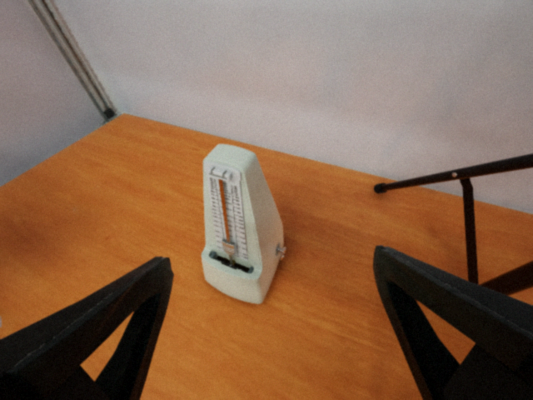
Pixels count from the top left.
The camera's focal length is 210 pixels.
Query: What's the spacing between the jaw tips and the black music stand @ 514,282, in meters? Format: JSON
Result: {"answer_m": 0.269}
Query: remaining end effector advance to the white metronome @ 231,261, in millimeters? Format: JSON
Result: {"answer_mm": 117}
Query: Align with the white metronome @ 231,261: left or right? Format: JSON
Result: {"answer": "left"}
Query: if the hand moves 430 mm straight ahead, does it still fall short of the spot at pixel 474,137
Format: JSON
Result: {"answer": false}
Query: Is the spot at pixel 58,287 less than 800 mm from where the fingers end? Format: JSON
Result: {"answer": true}
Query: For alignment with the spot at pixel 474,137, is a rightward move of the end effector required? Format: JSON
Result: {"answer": true}
